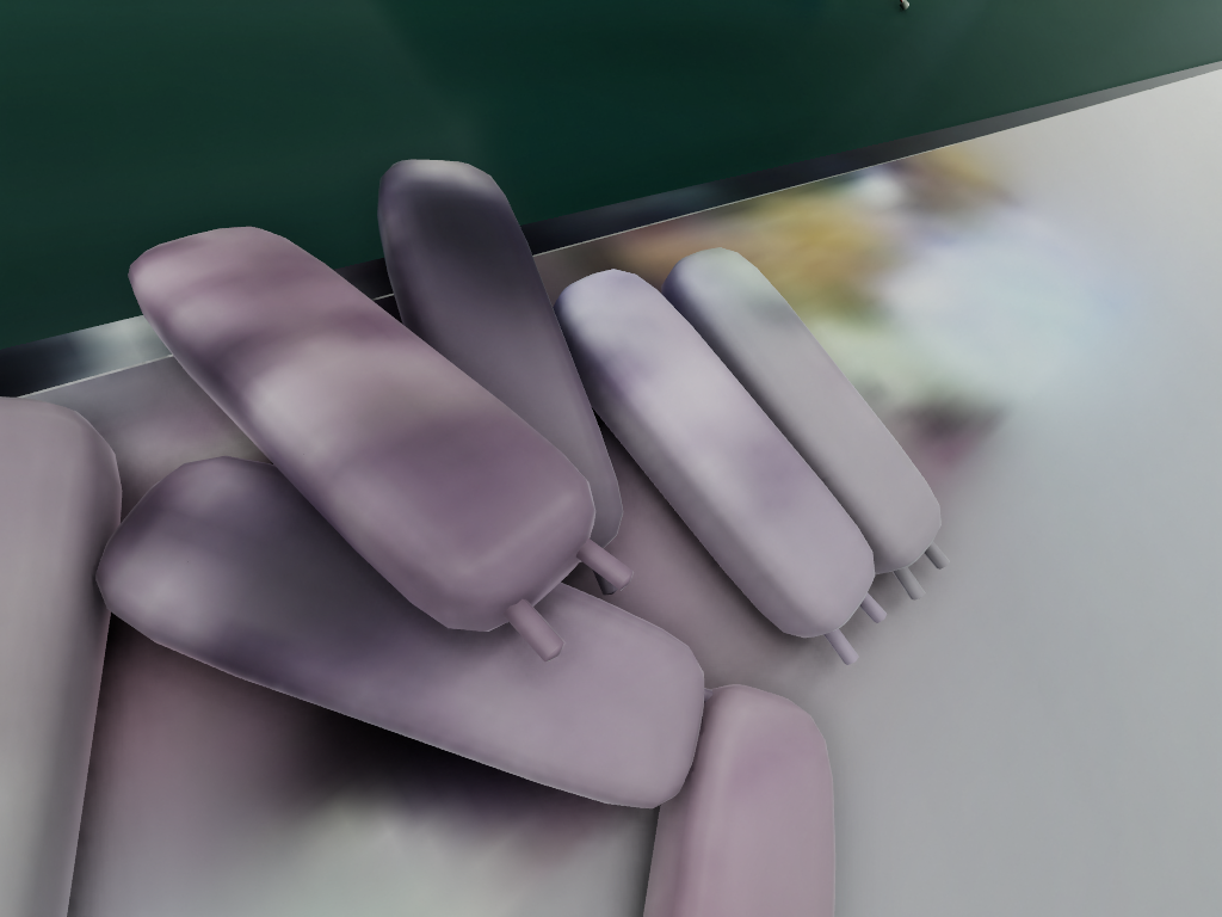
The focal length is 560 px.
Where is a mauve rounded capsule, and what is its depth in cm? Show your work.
Location: (232, 319)
Edges: (307, 501), (443, 356)
Apparent size = √((443 - 307)² + (501 - 356)²) = 199 px
Actual size ≈ 2.9 cm
Distance = focal length × actual size / apparent size = 560 × 2.9 / 199 = 8.2 cm
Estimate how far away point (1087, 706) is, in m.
0.154
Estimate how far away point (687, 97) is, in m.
0.238
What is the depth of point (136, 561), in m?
0.075
